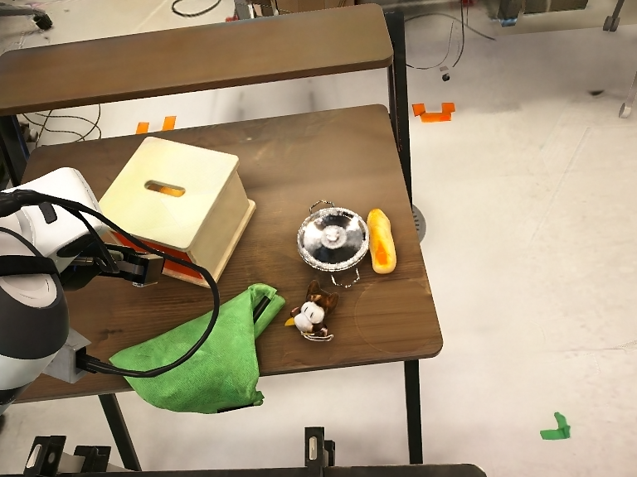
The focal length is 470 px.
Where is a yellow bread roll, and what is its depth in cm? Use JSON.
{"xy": [380, 256], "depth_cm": 63.1}
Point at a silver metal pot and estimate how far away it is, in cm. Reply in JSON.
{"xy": [336, 272], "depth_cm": 62.9}
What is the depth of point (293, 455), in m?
1.183
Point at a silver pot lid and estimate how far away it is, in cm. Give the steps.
Location: (328, 250)
Endpoints: (296, 238), (369, 238)
Size in the image = 369 − 296 = 73 px
Physical size ≈ 9.9 cm
Depth = focal length × physical size / size in the image = 470 × 9.9 / 73 = 63.7 cm
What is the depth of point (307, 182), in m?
0.738
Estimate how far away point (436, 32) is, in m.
2.031
